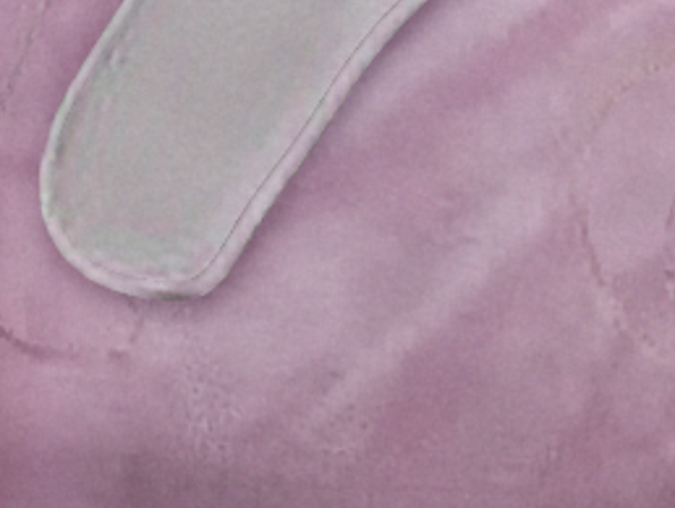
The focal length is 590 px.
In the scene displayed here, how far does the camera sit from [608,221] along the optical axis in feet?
0.51

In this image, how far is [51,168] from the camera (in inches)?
6.72

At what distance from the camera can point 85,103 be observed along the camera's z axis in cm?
17.1

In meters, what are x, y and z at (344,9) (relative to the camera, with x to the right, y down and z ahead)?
(0.000, -0.072, 0.163)

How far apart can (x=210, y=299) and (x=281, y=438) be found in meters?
0.04

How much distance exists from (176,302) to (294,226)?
0.04 m

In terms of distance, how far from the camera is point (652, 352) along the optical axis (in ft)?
0.50

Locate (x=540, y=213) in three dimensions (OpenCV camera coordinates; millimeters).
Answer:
(56, -12, 157)

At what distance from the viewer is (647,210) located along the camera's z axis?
0.504ft

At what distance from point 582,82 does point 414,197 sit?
6.1 centimetres

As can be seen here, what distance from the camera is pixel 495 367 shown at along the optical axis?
6.16 inches

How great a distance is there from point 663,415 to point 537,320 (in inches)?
1.94

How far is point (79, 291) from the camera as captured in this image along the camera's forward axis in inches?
6.80

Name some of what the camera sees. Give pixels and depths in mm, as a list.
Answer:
- white slipper [179,174]: 166 mm

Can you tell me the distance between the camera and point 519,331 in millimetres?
156
